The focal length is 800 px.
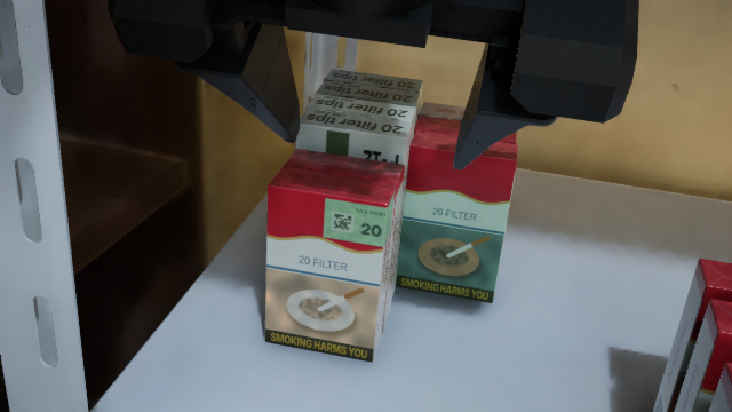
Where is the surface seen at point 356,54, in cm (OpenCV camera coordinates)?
(-0.7, -11.6, 61.4)

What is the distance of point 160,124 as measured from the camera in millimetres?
682

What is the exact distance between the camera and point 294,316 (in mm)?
388

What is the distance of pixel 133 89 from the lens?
0.676 meters

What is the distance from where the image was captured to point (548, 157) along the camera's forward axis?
63.6 centimetres

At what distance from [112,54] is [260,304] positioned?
33.6cm

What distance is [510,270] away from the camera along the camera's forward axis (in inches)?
18.86

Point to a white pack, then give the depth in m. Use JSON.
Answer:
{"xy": [396, 112], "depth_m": 0.417}

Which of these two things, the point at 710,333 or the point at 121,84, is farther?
the point at 121,84

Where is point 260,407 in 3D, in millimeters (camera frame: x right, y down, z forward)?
(-47, 90, 357)

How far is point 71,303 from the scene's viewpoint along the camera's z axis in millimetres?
265

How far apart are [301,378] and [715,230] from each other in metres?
0.324

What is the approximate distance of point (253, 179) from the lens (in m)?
0.707

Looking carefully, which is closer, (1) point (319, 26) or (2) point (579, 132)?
(1) point (319, 26)

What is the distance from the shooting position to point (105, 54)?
0.669m

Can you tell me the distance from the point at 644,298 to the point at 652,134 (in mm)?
191

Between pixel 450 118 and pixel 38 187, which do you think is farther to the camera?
pixel 450 118

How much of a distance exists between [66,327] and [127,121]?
1.469 ft
